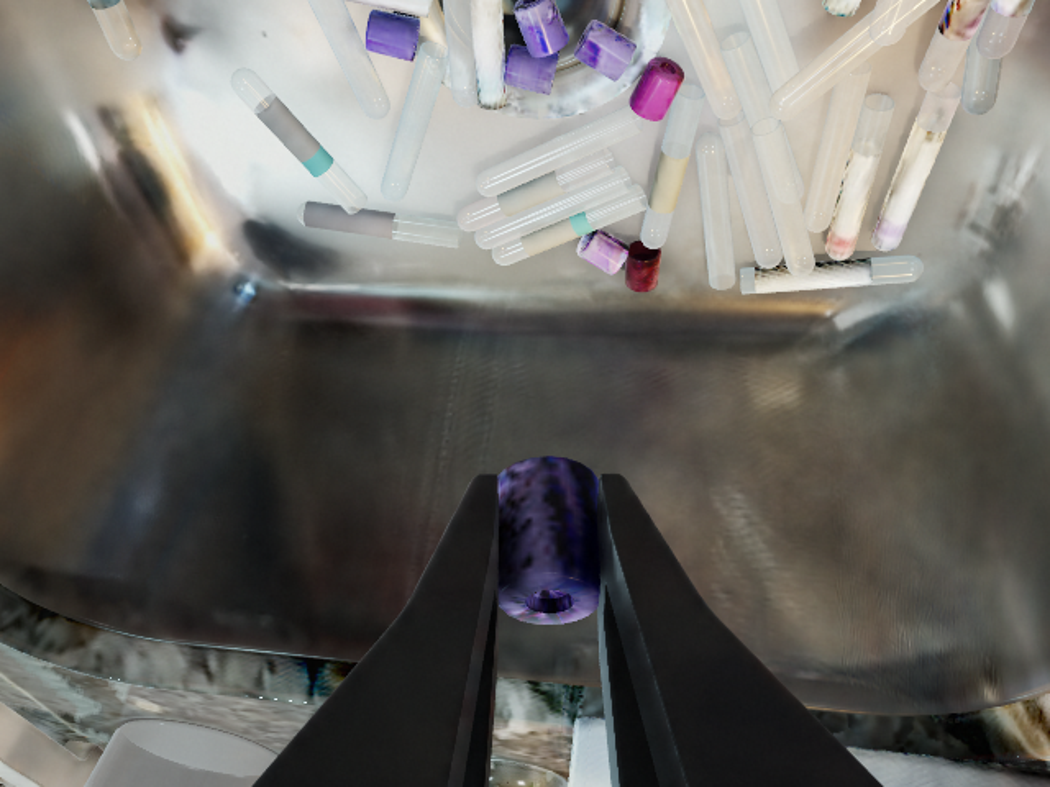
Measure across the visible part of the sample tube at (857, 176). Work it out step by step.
Actual size ~ 7.2 cm
Edges: (835, 258), (881, 95)
Size in pixels = sqrt((881 - 835)**2 + (258 - 95)**2) = 169 px
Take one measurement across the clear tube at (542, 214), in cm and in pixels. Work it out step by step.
Actual size ~ 7.6 cm
Edges: (477, 244), (629, 176)
Size in pixels = sqrt((629 - 477)**2 + (244 - 176)**2) = 167 px
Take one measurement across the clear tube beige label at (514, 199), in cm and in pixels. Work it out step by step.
Actual size ~ 7.6 cm
Edges: (457, 223), (613, 159)
Size in pixels = sqrt((613 - 457)**2 + (223 - 159)**2) = 169 px
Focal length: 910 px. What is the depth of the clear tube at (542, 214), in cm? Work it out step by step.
Distance = focal length * actual size / size in pixels = 910 * 7.6 / 167 = 41.4 cm
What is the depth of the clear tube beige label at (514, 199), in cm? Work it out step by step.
Distance = focal length * actual size / size in pixels = 910 * 7.6 / 169 = 40.9 cm
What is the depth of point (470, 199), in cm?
41.7
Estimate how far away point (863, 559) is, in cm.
37.0
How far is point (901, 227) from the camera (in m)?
0.377
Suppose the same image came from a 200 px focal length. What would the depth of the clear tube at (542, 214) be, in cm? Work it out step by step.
Distance = focal length * actual size / size in pixels = 200 * 7.6 / 167 = 9.1 cm
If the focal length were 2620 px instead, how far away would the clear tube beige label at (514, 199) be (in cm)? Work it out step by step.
Distance = focal length * actual size / size in pixels = 2620 * 7.6 / 169 = 117.8 cm
